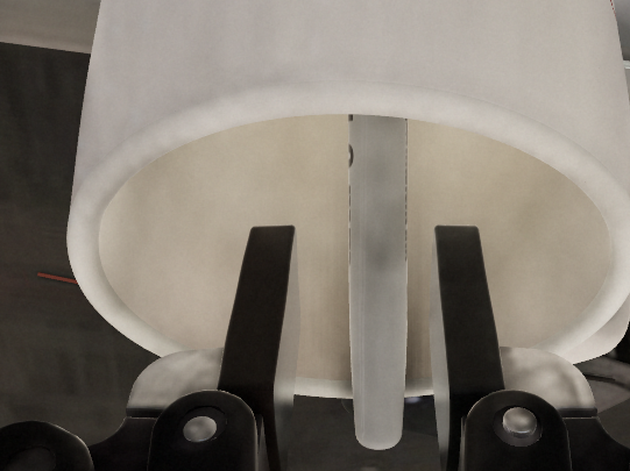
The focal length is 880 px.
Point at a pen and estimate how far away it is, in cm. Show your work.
Location: (381, 304)
Edges: (349, 282), (407, 282)
Span in pixels = 407 - 349 = 58 px
True span ≈ 1.1 cm
Depth = focal length * true span / span in pixels = 880 * 1.1 / 58 = 16.7 cm
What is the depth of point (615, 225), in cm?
12.2
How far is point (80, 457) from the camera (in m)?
0.099
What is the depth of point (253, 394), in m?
0.110
